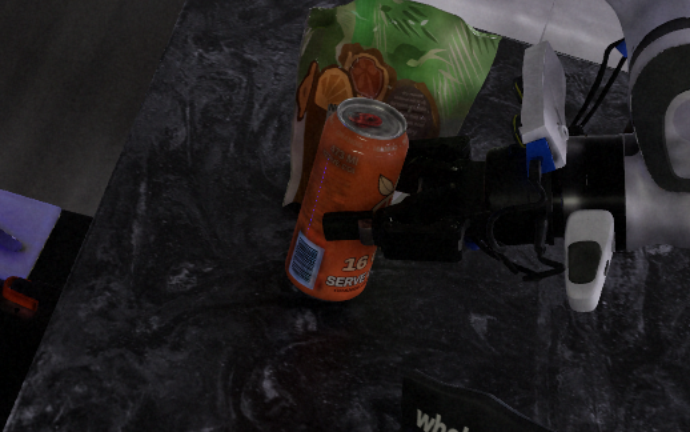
Report the depth value at the orange can at (313, 266). Give it in centimeters.
=> 143 cm.
how far is it the orange can at (313, 266) to the point at (309, 255)
Give it in centimeters.
=> 1 cm.
How far does the point at (441, 44) sit from the point at (486, 211), in centimeters?
=> 19 cm.
Roughly how far is the point at (343, 208) from the point at (580, 182) in the actual scene, in centimeters?
=> 18 cm.
Estimate depth: the point at (580, 182). Give it in centimeters.
=> 136 cm.
Which is further off, the point at (441, 44) or the point at (418, 400)?
=> The point at (441, 44).
